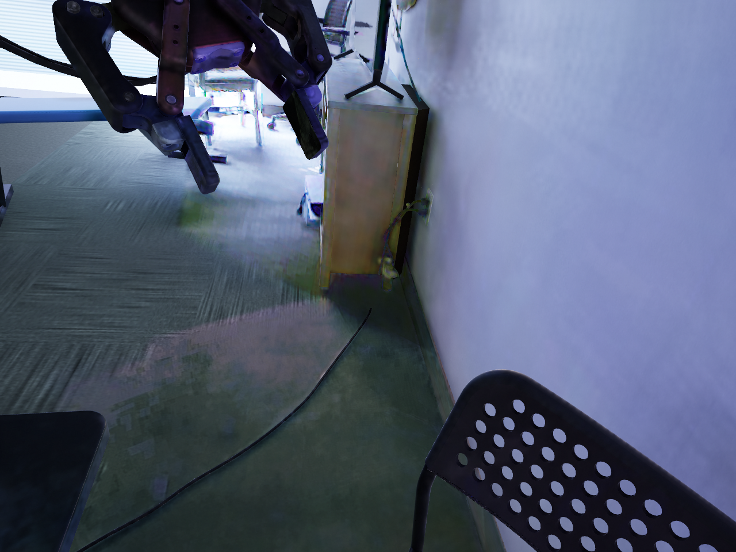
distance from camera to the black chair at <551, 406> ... 47 centimeters
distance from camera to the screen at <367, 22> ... 178 centimeters
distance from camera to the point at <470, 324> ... 125 centimeters
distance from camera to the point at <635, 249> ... 64 centimeters
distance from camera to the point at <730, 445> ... 50 centimeters
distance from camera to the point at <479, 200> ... 120 centimeters
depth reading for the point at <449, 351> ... 142 centimeters
